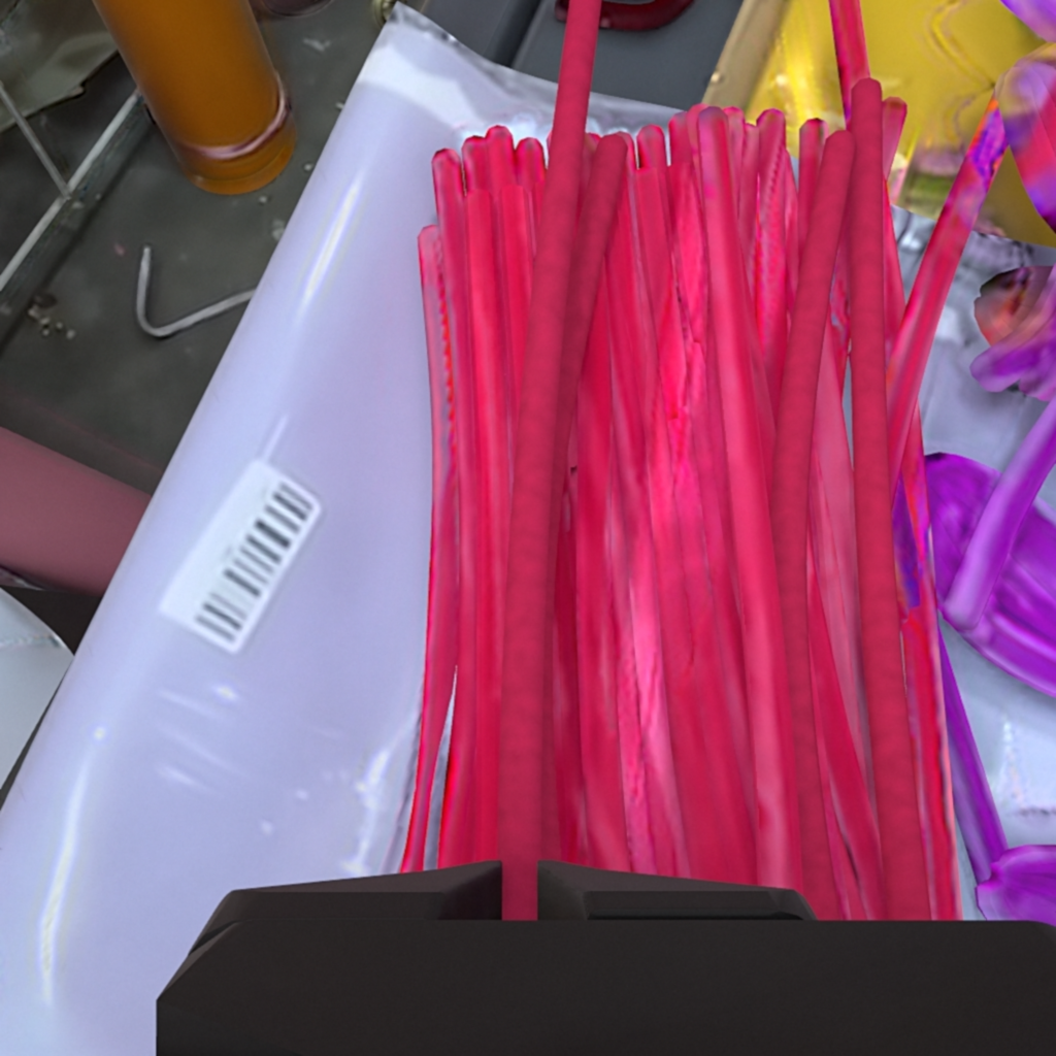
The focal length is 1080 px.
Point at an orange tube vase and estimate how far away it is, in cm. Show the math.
Location: (246, 132)
Edge pixels: (149, 108), (266, 46)
Size in pixels = √((266 − 149)² + (108 − 46)²) = 132 px
Real size ≈ 10.2 cm
Depth = focal length × real size / size in pixels = 1080 × 10.2 / 132 = 83.5 cm
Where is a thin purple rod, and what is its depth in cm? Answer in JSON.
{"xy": [968, 777], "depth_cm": 21.1}
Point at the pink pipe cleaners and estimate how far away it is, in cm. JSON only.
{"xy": [772, 710], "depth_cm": 18.3}
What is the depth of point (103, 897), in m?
0.210
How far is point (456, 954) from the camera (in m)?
0.081
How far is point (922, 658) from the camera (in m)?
0.217
